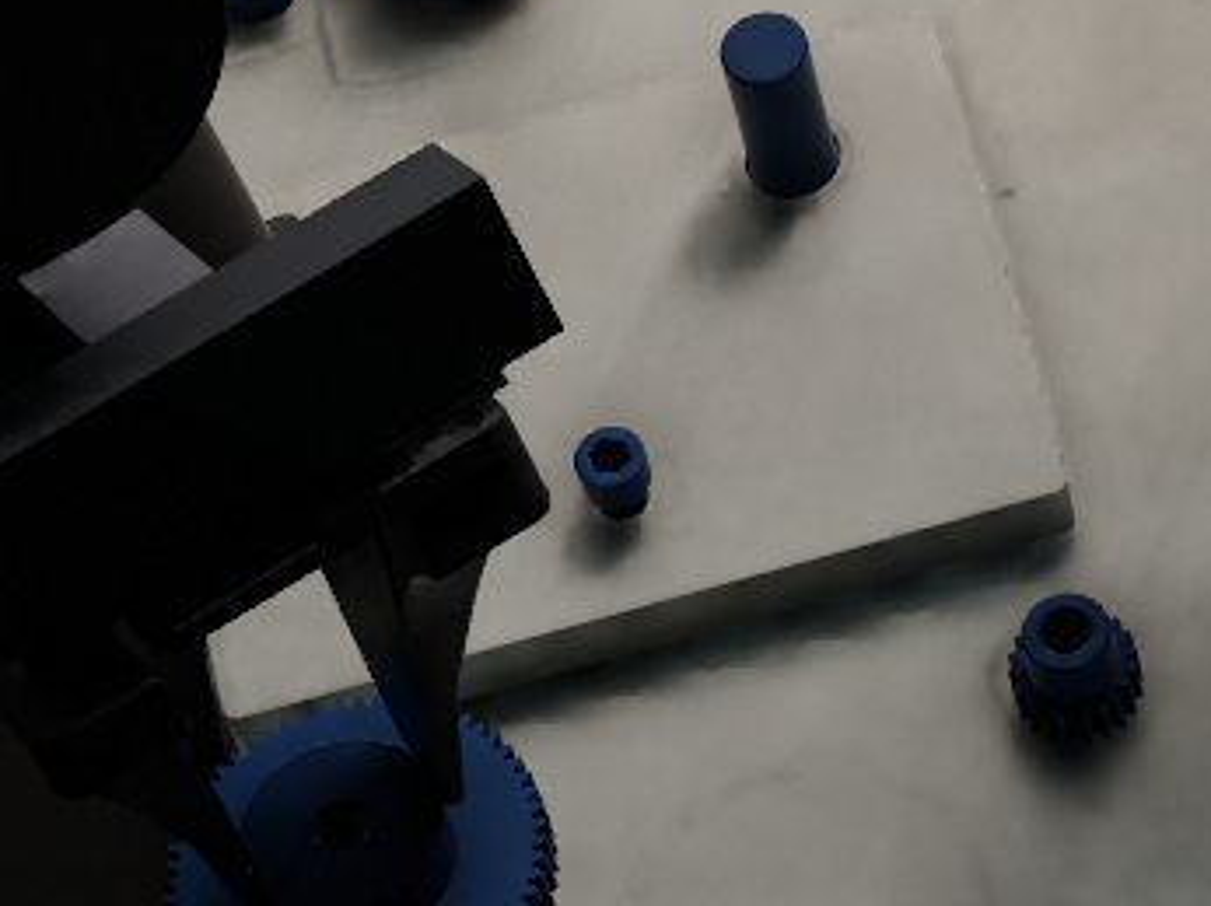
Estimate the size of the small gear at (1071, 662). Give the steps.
Real span ~ 2.6 cm
Opposite edges: (1055, 595), (1091, 739)
Span in pixels = sqrt((1091 - 1055)**2 + (739 - 595)**2) = 148 px
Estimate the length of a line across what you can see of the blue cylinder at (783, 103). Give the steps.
Real span ~ 1.6 cm
Opposite edges: (735, 116), (821, 94)
Span in pixels = sqrt((821 - 735)**2 + (116 - 94)**2) = 89 px
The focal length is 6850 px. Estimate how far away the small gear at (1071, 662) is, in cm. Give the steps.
Distance from the camera = focal length * real span / span in pixels = 6850 * 2.6 / 148 = 120.3 cm
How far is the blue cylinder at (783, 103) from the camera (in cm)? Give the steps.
Distance from the camera = focal length * real span / span in pixels = 6850 * 1.6 / 89 = 123.1 cm
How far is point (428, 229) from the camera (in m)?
0.926
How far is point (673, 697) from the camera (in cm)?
117.5
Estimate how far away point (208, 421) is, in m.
0.920
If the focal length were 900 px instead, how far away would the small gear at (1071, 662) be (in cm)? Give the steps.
Distance from the camera = focal length * real span / span in pixels = 900 * 2.6 / 148 = 15.8 cm
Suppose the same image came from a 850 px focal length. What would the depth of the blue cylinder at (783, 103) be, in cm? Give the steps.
Distance from the camera = focal length * real span / span in pixels = 850 * 1.6 / 89 = 15.3 cm
